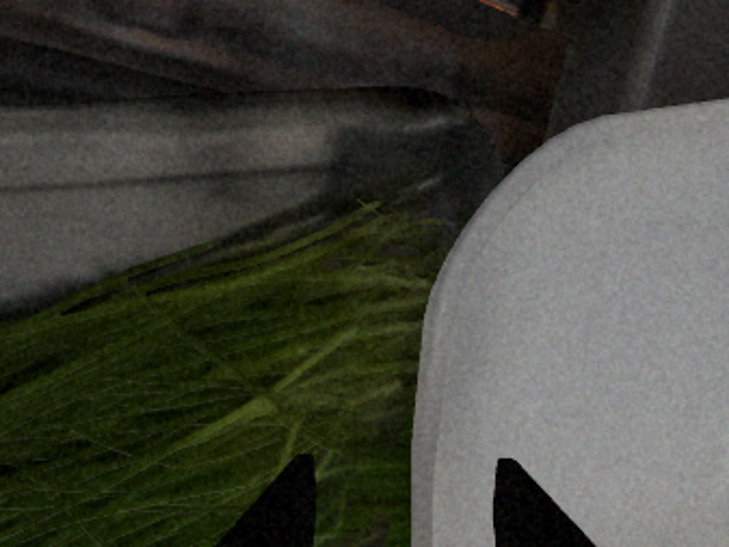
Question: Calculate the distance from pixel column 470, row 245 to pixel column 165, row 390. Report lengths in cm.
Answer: 20.4cm

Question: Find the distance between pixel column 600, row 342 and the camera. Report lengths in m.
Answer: 0.159m

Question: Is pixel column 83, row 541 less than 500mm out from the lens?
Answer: yes

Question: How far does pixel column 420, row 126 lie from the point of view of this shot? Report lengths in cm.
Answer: 26.5cm

